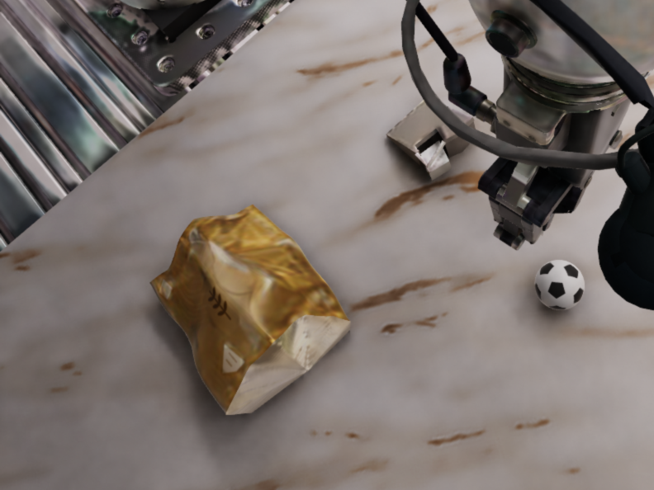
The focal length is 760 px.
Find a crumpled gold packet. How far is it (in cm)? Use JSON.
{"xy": [276, 313], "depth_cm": 51.1}
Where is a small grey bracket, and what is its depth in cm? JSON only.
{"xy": [425, 124], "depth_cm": 60.1}
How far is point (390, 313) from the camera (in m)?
0.556
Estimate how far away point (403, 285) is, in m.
0.563
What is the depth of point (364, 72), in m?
0.655
